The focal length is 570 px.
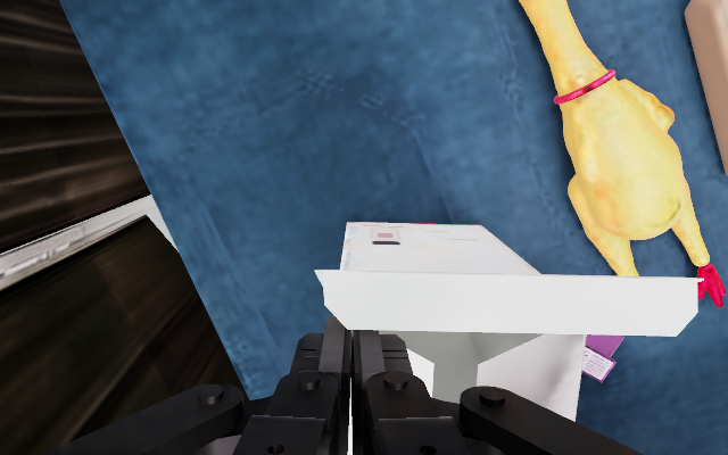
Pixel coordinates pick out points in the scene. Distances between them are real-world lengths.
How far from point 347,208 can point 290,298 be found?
0.083 meters

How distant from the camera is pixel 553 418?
10.2cm

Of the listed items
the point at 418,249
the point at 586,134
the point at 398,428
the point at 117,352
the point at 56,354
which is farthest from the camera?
the point at 117,352

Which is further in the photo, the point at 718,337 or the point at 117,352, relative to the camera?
the point at 117,352

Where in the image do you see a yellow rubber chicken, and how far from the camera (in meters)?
[617,209], 0.369 meters

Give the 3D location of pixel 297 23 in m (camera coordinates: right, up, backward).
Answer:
(-0.046, 0.142, -0.395)

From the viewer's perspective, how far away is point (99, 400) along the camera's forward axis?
65.5cm

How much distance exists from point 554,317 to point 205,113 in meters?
0.328

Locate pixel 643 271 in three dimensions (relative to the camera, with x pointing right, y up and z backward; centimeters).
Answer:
(21.3, -3.3, -43.2)

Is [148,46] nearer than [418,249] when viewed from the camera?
No

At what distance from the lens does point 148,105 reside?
0.406m

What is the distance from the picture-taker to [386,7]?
0.392m

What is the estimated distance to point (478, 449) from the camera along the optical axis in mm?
104

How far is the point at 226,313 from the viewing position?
44.0cm

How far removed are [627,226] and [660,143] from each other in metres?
0.056

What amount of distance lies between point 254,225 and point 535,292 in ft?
1.012

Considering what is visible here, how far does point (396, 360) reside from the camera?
0.446ft

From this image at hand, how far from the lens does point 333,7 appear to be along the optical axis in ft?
1.287
